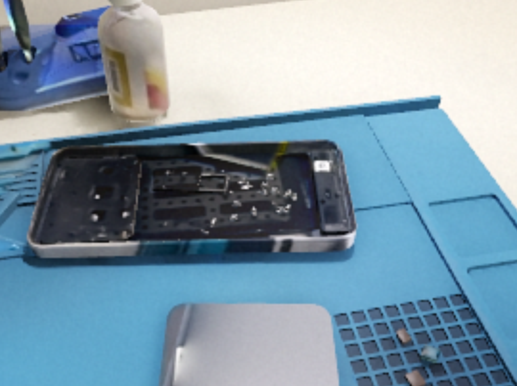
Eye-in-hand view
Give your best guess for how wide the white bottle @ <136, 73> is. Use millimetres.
37 mm
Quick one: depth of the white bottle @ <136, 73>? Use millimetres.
342 mm
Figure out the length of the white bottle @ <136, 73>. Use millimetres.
70 mm
